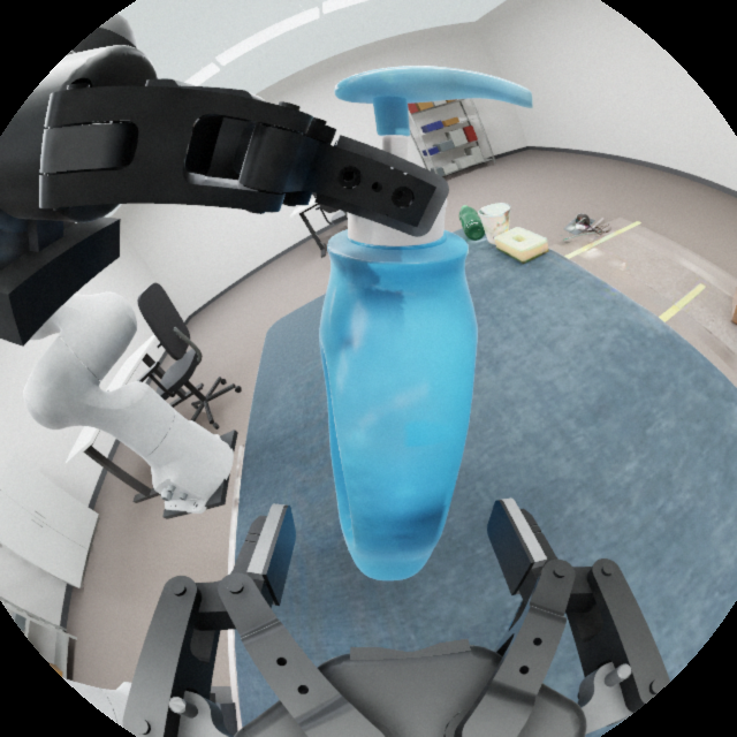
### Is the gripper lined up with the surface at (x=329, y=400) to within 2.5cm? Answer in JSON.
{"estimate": false}

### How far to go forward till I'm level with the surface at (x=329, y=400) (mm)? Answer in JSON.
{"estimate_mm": 32}

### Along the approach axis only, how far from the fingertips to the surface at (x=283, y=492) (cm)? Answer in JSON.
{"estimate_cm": 24.6}

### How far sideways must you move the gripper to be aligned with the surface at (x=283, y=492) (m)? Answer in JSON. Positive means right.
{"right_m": -0.139}

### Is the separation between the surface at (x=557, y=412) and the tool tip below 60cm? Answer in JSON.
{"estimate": true}

